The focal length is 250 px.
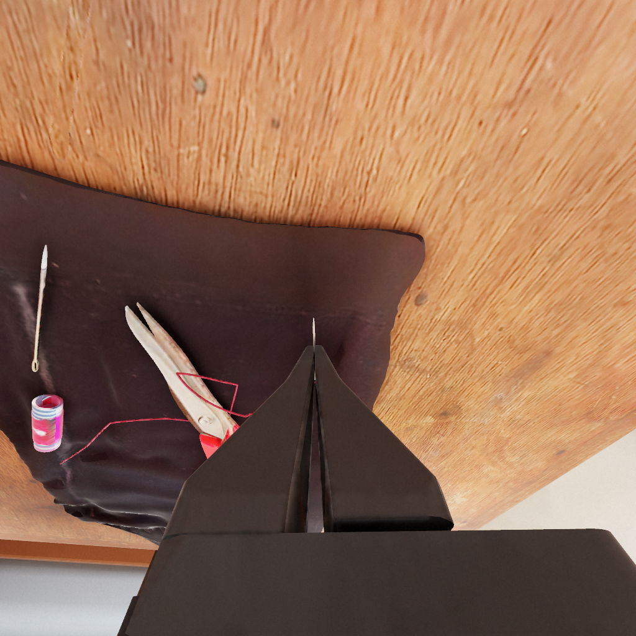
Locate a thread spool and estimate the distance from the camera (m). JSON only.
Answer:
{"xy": [46, 427], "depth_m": 0.148}

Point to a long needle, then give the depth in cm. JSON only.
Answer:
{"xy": [43, 270], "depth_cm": 10.4}

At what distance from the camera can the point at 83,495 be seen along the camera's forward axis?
22.1cm

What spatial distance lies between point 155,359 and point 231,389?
44mm

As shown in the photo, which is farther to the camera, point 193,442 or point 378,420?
point 193,442

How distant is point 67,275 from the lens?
0.109 metres

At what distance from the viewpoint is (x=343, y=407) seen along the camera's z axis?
0.212 ft

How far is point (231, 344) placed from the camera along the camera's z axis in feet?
0.426

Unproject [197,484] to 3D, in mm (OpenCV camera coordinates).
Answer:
(-21, 29, 43)

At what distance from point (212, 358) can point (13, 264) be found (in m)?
0.090

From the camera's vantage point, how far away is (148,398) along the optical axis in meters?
0.154

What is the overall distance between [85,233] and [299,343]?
10.1 centimetres

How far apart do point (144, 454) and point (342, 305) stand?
0.190 meters

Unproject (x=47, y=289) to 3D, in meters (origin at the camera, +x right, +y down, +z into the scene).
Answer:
(-0.123, -0.013, 0.113)

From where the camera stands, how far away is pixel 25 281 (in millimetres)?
110

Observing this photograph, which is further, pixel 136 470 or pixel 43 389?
pixel 136 470

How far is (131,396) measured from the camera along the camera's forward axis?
150mm

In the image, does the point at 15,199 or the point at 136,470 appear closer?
the point at 15,199

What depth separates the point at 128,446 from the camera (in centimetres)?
18.1
